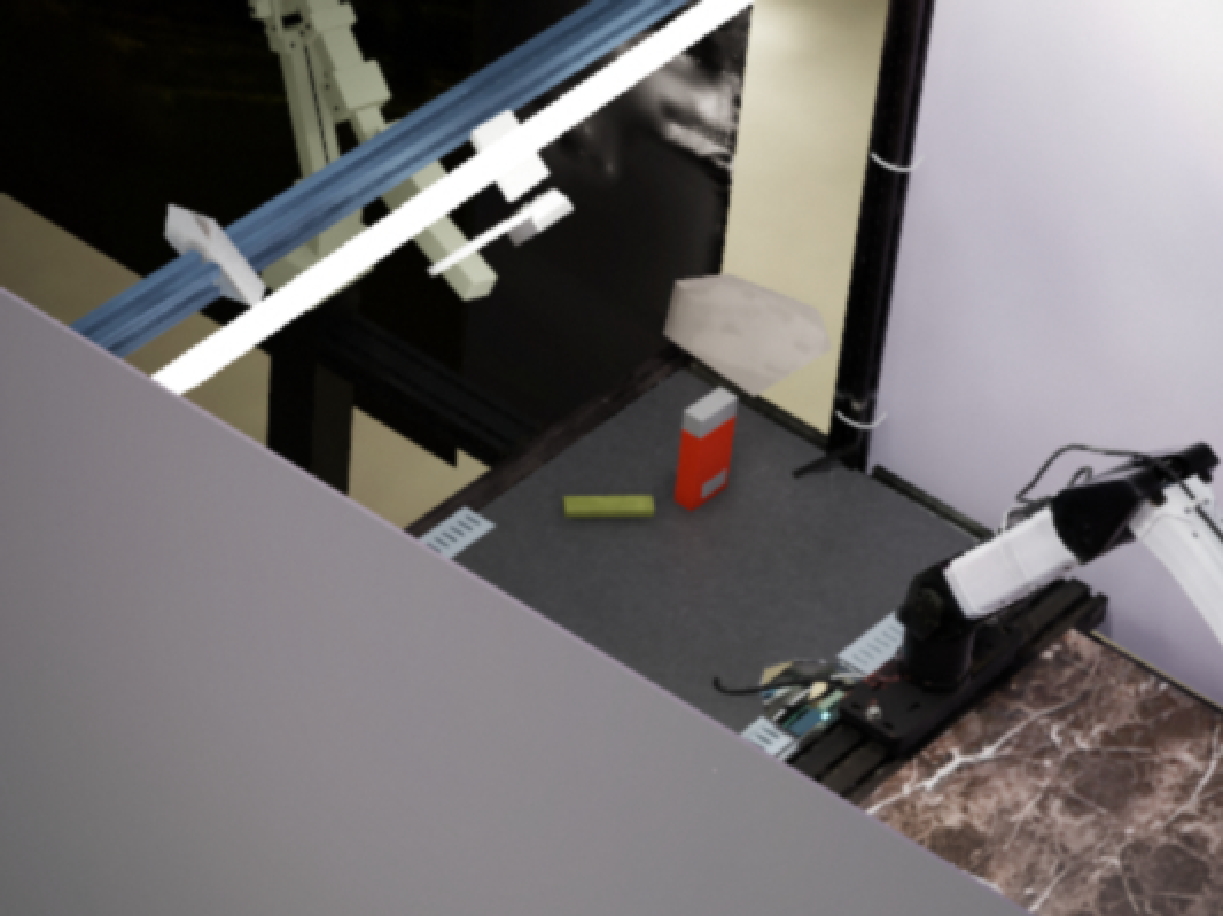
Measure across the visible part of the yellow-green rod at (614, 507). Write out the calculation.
Actual size ≈ 8.5 cm
Opposite edges: (562, 507), (653, 507)
Apparent size = 653 − 562 = 91 px
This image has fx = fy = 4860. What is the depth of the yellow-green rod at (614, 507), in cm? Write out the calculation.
Depth = focal length × actual size / apparent size = 4860 × 8.5 / 91 = 454.0 cm
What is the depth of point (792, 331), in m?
4.615
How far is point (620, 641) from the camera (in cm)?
440.3
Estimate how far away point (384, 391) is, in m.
4.734
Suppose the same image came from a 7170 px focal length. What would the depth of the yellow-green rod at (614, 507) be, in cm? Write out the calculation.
Depth = focal length × actual size / apparent size = 7170 × 8.5 / 91 = 669.7 cm
